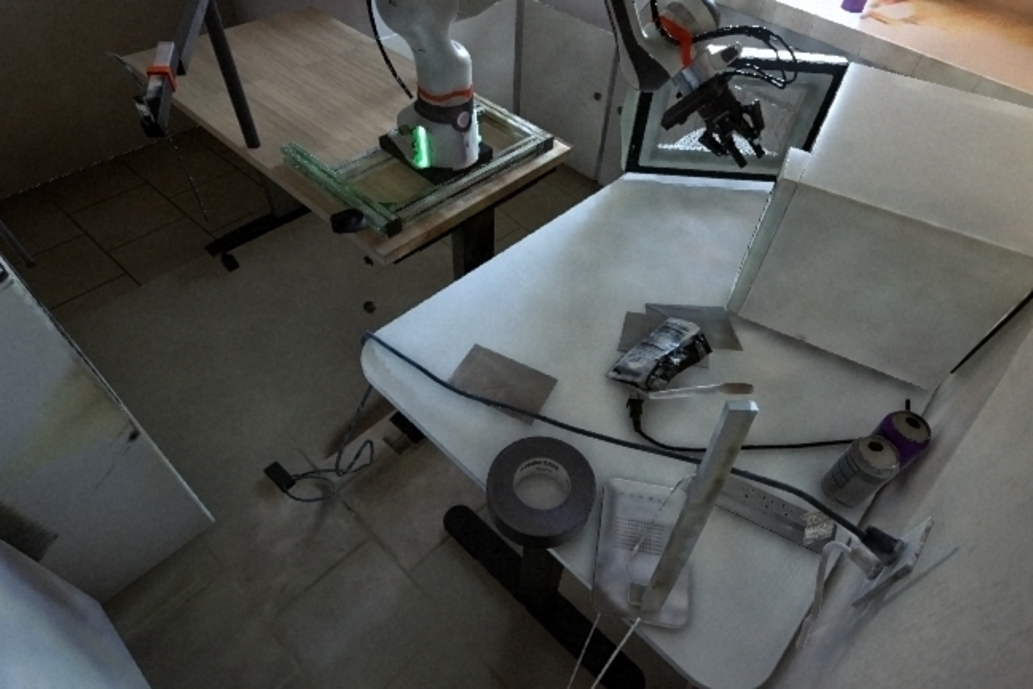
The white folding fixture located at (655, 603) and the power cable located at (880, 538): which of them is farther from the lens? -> the white folding fixture
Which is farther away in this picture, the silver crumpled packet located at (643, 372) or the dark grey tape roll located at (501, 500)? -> the silver crumpled packet
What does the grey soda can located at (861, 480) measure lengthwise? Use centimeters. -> 12.6cm
